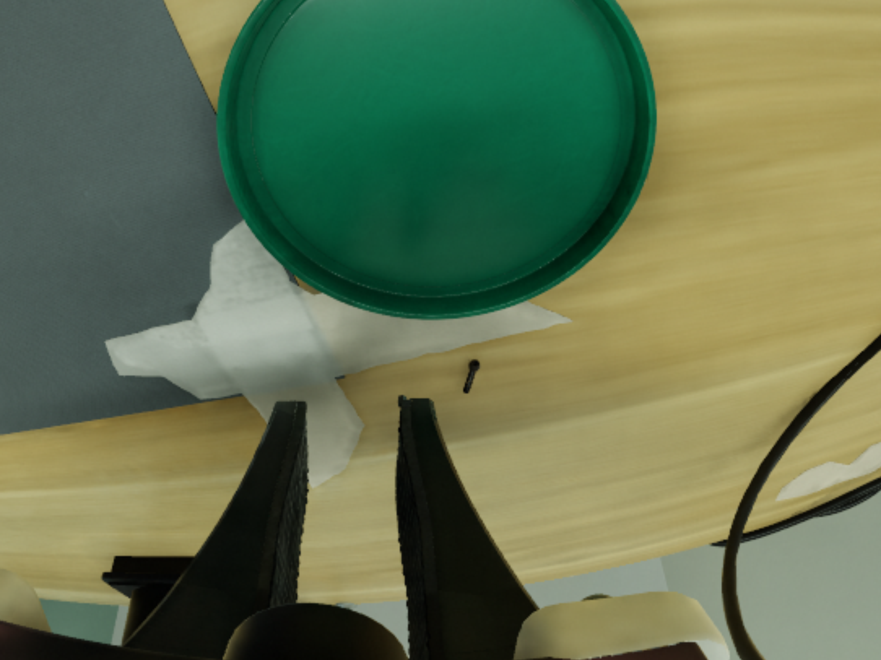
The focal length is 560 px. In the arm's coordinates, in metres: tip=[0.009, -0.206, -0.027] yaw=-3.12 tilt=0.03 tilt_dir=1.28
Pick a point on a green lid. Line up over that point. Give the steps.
Green lid: pixel (397, 134)
Where the gripper would land: (357, 320)
Error right in the image ≈ 0.009 m
Error up in the image ≈ 0.055 m
Image right, in the arm's axes = (cos(yaw), sin(yaw)) = (cos(-3.12), sin(-3.12)) = (-1.000, -0.022)
Image up, in the arm's axes = (-sin(yaw), cos(yaw)) = (0.022, -1.000)
Move = error right * image right + error up * image up = 0.009 * (-1.000, -0.022) + 0.055 * (0.022, -1.000) = (-0.008, -0.055) m
Goal = tip + move = (0.009, -0.206) + (-0.008, -0.055) = (0.001, -0.261) m
Distance to move = sqrt((-0.008)^2 + (-0.055)^2) = 0.056 m
Already lined up (within 0.02 m)? 0.056 >= 0.02, so no
